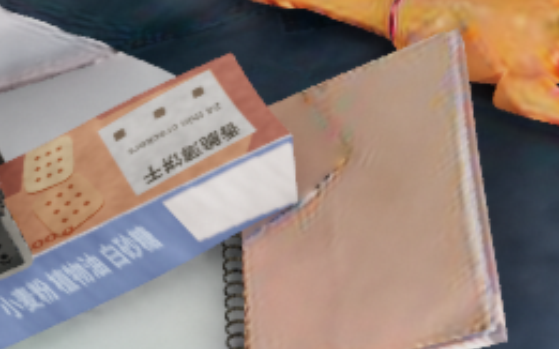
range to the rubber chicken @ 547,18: 0.641 meters
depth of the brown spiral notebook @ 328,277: 0.584 meters
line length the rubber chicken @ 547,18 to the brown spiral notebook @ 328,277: 0.194 meters
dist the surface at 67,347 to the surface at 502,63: 0.285 meters
